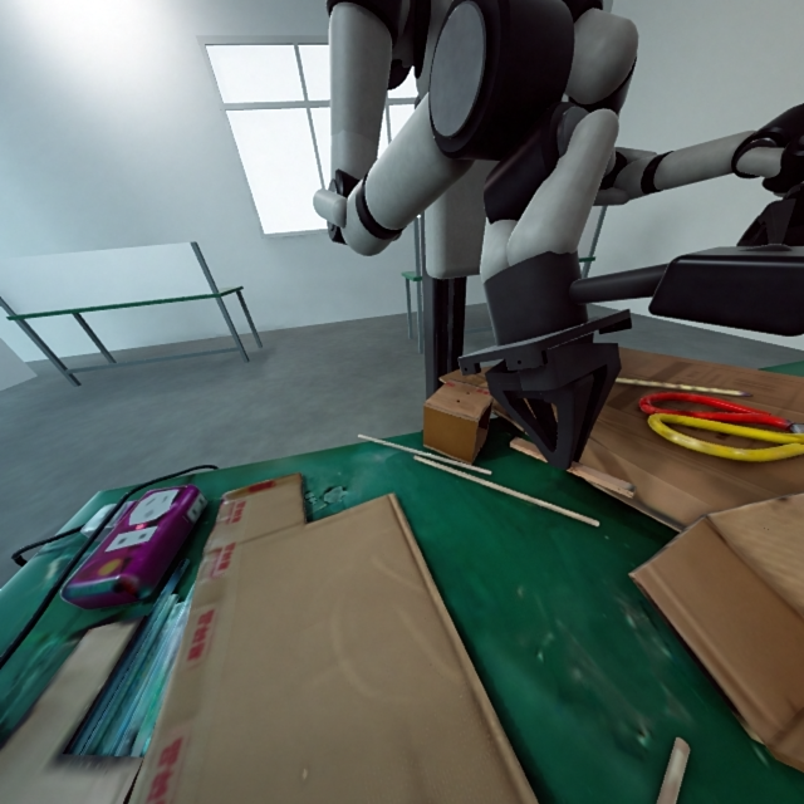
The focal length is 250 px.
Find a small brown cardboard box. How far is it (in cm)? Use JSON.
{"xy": [450, 425], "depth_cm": 30.3}
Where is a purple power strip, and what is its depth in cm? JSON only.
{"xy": [112, 567], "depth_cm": 20.6}
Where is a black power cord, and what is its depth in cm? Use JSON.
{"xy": [86, 547], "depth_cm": 23.1}
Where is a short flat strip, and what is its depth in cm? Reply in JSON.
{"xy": [599, 475], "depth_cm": 16.9}
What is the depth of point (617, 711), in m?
0.146
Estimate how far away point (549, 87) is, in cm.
13.7
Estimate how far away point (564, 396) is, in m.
0.145
